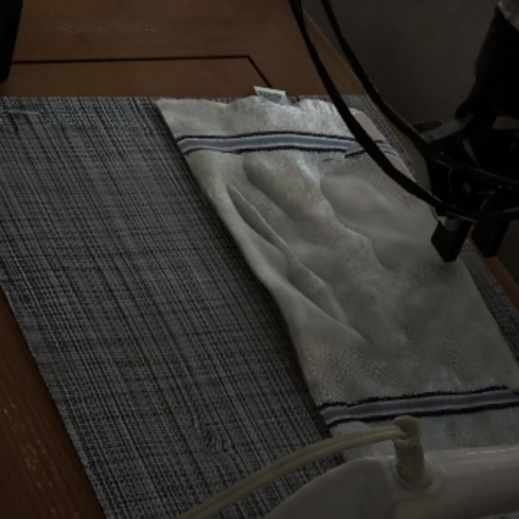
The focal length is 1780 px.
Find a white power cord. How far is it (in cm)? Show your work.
Location: (320, 450)
Edge pixels: (196, 506), (397, 426)
Apparent span = sqrt((397 - 196)**2 + (506 - 426)**2) = 216 px
Physical span ~ 9.2 cm
Distance from the camera = focal length * physical span / apparent span = 1780 * 9.2 / 216 = 75.8 cm
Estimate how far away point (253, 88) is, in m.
1.212
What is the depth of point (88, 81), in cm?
115.5
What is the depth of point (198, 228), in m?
1.075
